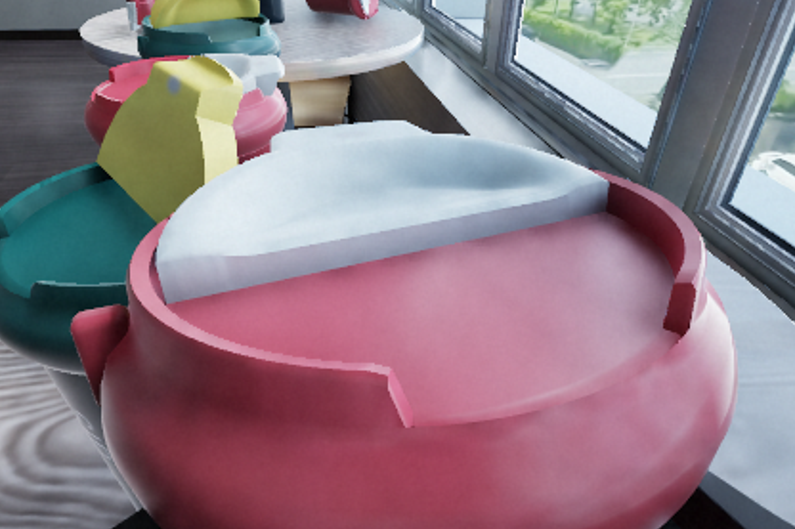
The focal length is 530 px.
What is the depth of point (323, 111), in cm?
147.5
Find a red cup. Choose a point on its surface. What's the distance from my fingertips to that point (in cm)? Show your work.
Where the fingertips would meet: at (445, 464), depth ≈ 10.9 cm
Red cup: at (356, 300), depth ≈ 6.5 cm
Ahead = object depth − fingertip depth = 6.5 − 10.9 = -4.4 cm
Right of the fingertips ≈ -1.0 cm
Down from the fingertips ≈ -3.8 cm
Straight-line distance = √(ahead² + right² + down²) = √((-4.4)² + (-1.0)² + (-3.8)²) = 5.9 cm
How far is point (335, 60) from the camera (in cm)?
80.8
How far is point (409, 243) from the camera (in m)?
0.077
